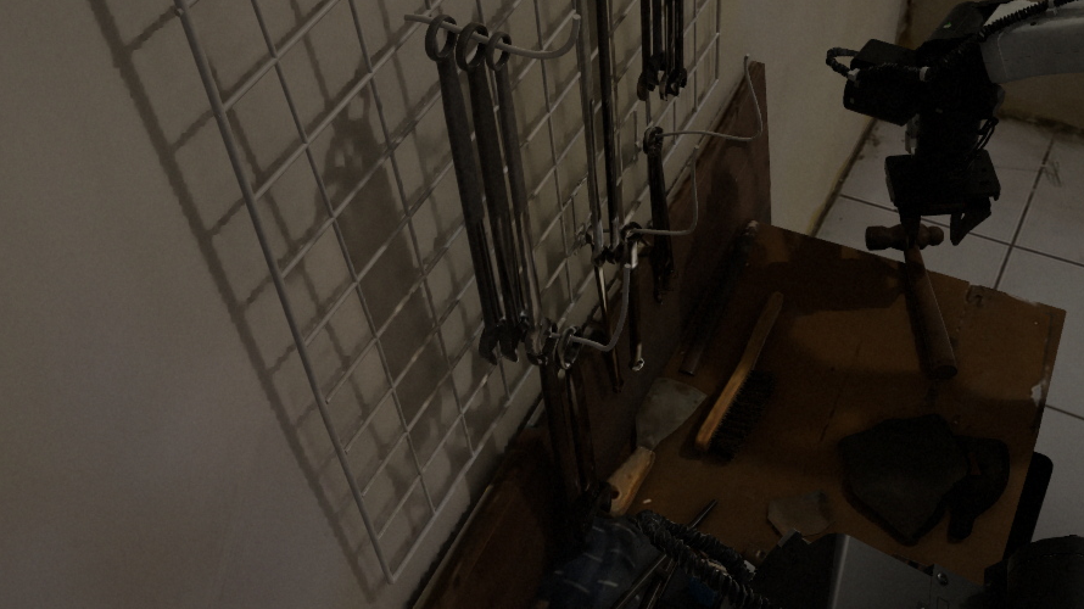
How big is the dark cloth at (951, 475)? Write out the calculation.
Real size ~ 15.0 cm
Edge pixels: (850, 481), (1009, 473)
Size in the image = sqrt((1009 - 850)**2 + (481 - 473)**2) = 159 px
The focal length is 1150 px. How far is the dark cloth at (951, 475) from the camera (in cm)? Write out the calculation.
Depth = focal length * real size / size in the image = 1150 * 15.0 / 159 = 108.5 cm
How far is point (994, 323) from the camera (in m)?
1.219
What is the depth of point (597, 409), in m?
1.083
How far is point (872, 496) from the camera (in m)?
1.080
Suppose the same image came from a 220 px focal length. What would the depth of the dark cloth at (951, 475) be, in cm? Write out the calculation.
Depth = focal length * real size / size in the image = 220 * 15.0 / 159 = 20.8 cm
